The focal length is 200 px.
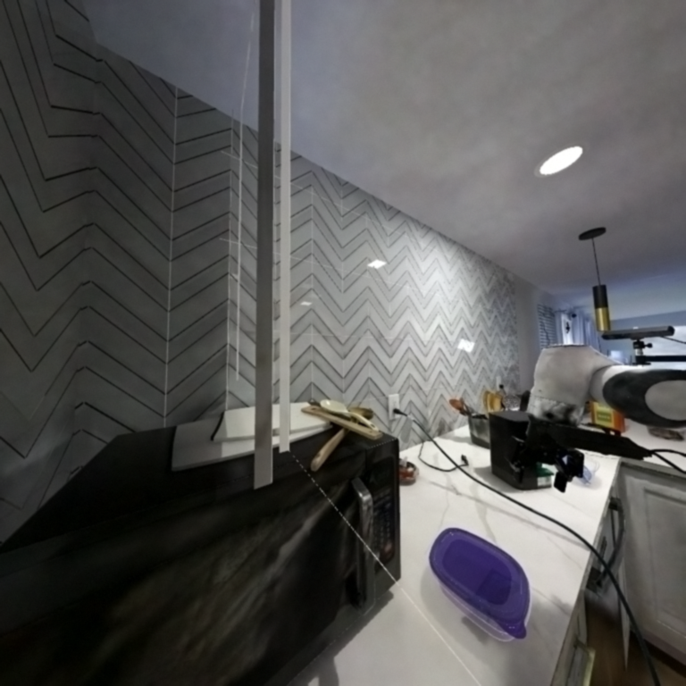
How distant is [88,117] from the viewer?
500 mm

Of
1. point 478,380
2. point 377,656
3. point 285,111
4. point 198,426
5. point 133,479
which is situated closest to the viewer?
point 285,111

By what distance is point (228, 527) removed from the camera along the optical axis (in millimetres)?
261

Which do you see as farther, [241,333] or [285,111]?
[241,333]

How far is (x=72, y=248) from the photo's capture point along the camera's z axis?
0.45 m

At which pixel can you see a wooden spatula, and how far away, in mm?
[370,435], 390 mm

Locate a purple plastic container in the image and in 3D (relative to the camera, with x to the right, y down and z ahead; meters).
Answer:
(495, 632), at (0.271, 0.515, 0.357)

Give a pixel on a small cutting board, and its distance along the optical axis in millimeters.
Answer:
(244,422), 499 millimeters

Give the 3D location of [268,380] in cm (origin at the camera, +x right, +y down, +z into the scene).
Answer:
(-8.5, 4.3, 22.8)

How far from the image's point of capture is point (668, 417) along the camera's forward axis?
1.048 feet

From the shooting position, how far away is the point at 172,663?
225mm

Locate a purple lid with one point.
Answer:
[503, 583]

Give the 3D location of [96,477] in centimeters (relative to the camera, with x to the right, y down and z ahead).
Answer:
(-37.1, 20.2, 30.2)

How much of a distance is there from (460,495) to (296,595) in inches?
26.46

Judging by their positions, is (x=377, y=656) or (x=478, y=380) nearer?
(x=377, y=656)

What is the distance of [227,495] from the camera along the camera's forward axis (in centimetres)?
26.5

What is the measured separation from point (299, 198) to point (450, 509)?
1264 mm

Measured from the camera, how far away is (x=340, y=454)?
0.38 metres

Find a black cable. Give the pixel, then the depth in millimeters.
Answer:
[623, 603], 472 millimeters

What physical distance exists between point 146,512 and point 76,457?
46.5 centimetres

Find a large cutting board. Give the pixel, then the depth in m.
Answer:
(199, 447), 0.385 m

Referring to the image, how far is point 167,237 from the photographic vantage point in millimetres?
584

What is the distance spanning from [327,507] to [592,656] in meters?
0.70
